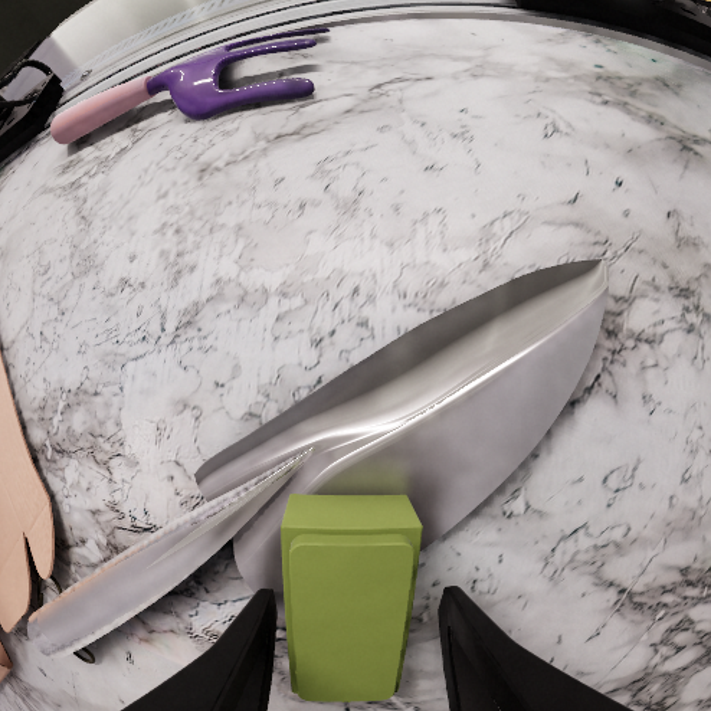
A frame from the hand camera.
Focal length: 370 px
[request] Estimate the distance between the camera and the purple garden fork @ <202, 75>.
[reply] 15.2 centimeters
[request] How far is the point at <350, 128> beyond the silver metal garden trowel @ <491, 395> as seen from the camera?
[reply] 4.7 centimeters
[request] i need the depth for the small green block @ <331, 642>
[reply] 7.2 centimeters
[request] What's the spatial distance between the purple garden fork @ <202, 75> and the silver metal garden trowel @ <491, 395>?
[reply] 21.4 centimeters
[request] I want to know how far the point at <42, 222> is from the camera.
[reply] 17.8 centimeters
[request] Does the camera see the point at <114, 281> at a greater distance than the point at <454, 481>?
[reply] yes
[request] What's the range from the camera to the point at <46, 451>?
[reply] 13.8 centimeters
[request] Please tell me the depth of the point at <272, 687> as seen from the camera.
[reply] 9.9 centimeters
